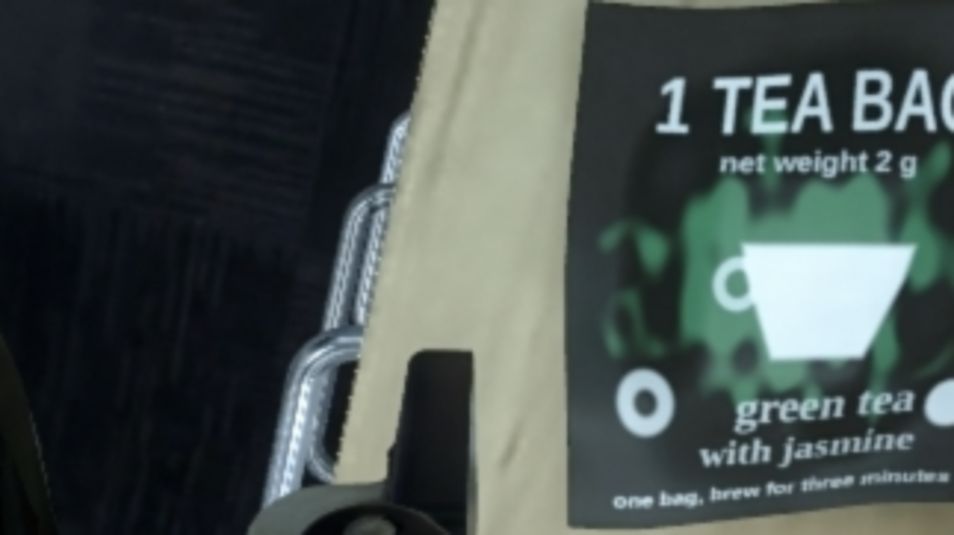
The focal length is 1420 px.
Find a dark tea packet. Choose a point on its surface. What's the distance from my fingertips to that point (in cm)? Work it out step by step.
Where the fingertips would meet: at (806, 396), depth ≈ 17.0 cm
Dark tea packet: at (858, 155), depth ≈ 18.8 cm
Ahead = object depth − fingertip depth = 18.8 − 17.0 = 1.8 cm
Right of the fingertips ≈ 1.0 cm
Down from the fingertips ≈ -3.1 cm
Total distance = √(ahead² + right² + down²) = √(1.8² + 1.0² + (-3.1)²) = 3.7 cm
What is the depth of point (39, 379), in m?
1.13
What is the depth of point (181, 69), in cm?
105.3
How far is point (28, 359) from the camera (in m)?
1.13
